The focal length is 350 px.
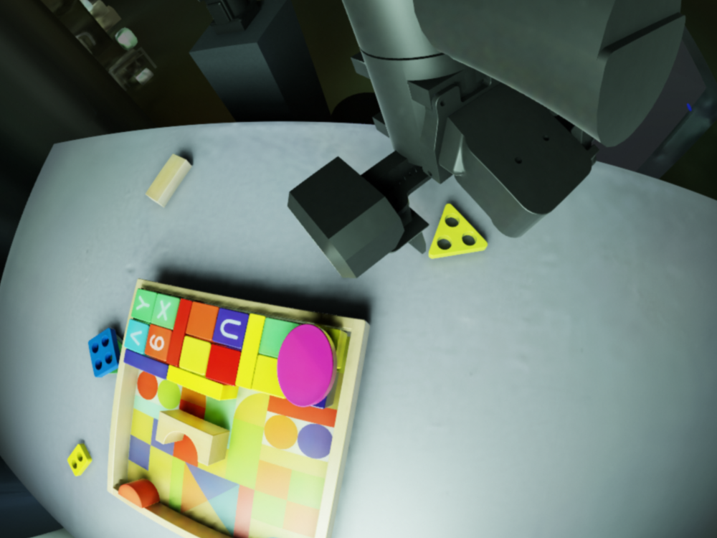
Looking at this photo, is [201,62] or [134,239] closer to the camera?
[134,239]

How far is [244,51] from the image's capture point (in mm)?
445

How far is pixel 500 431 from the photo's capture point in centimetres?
24.0

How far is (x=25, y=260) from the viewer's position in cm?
39.2

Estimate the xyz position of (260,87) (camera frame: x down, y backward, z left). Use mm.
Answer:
(-316, -530, 171)

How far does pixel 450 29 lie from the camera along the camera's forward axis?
0.075 metres

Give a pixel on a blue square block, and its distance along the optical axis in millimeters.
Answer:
(106,364), 291 millimeters

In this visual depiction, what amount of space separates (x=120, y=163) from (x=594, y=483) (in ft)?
2.190

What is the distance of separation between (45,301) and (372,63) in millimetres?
533

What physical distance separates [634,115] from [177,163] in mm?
412

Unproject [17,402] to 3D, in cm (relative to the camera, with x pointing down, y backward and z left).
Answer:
(20.9, -32.0, 53.2)

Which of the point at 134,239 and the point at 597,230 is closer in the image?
the point at 597,230

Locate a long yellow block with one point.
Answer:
(252, 348)

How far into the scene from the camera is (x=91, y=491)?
0.881 ft

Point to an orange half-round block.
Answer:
(139,497)

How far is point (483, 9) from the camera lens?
60 millimetres

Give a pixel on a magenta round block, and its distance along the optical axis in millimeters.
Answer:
(304,343), 235 millimeters

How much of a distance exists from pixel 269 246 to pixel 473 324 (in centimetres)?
19.5

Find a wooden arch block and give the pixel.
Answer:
(216,445)

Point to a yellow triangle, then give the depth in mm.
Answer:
(454,249), 279 mm

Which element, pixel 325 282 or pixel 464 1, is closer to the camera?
pixel 464 1

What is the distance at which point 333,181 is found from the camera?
174 mm

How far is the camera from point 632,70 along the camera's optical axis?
0.163ft
